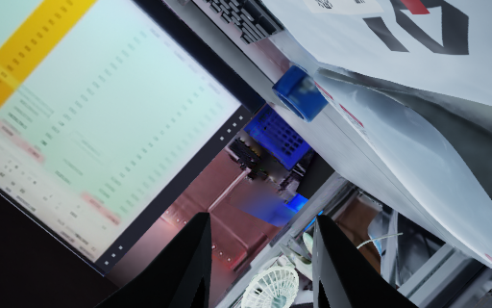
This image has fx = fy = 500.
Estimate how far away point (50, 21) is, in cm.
64.0
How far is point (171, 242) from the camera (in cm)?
9.8
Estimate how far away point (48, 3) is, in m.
0.637
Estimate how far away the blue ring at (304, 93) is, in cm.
71.2
